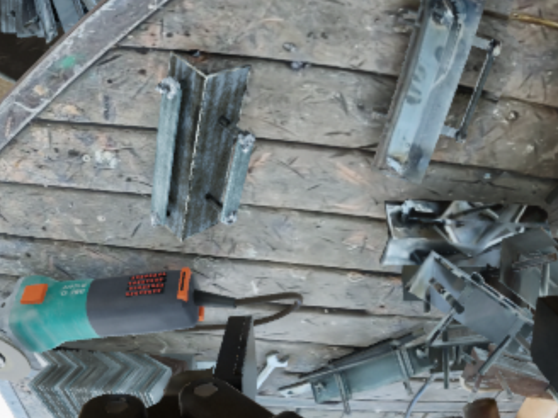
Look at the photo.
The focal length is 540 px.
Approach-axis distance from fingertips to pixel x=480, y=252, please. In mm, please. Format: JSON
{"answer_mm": 334}
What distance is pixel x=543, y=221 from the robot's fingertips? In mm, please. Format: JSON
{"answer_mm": 395}
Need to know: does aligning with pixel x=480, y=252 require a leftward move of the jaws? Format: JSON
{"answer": false}
